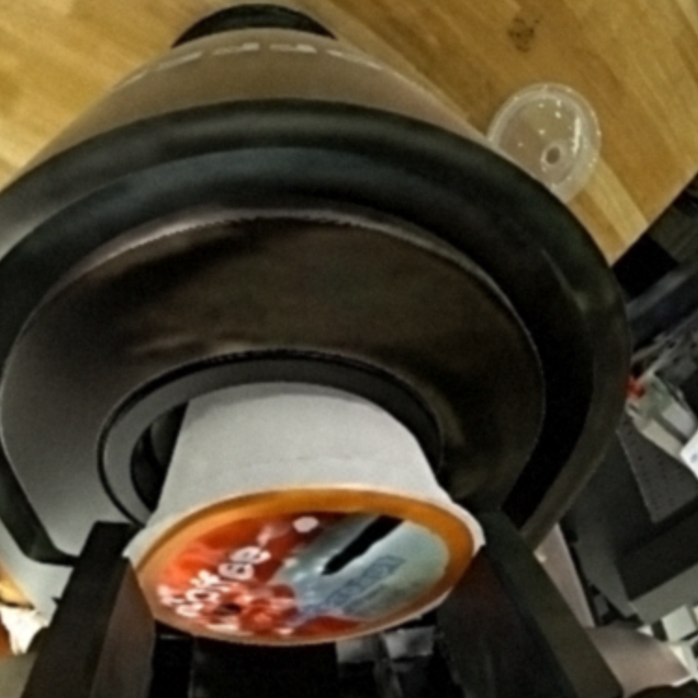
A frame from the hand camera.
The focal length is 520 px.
The Euclidean distance from the coffee pod seen at (x=376, y=549) to the black coffee machine seen at (x=84, y=327) measures four centimetres.
Measured point to point, the point at (x=249, y=575) and the point at (x=585, y=189) are thirty-nine centimetres apart.
Seen from the camera, the coffee pod seen at (x=376, y=549) lies at a depth of six centimetres.
Measured from the camera, the black coffee machine seen at (x=84, y=327) is six centimetres away.
